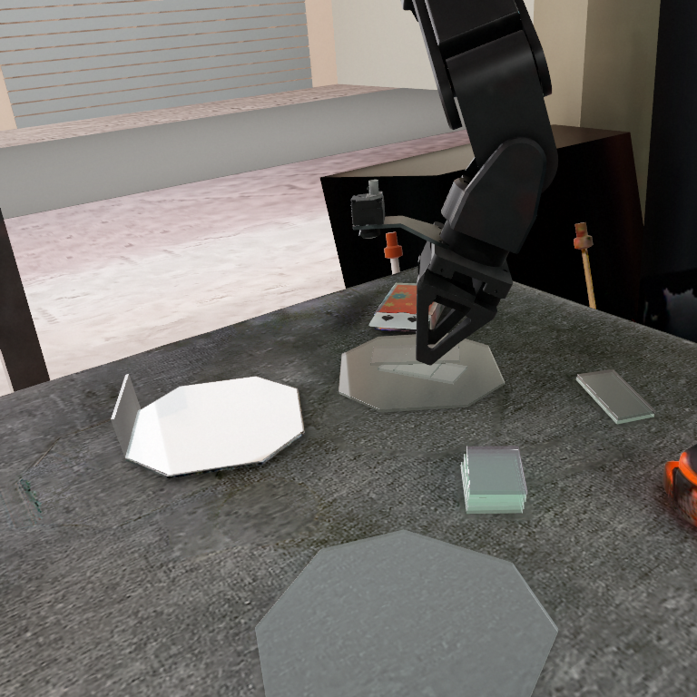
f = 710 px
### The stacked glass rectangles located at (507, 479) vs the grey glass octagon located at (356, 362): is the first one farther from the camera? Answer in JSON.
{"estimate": false}

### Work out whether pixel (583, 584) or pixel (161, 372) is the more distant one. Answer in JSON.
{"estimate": "pixel (161, 372)"}

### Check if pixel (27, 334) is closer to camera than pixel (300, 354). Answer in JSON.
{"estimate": false}

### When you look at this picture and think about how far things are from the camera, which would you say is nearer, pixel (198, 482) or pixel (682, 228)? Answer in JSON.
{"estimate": "pixel (198, 482)"}

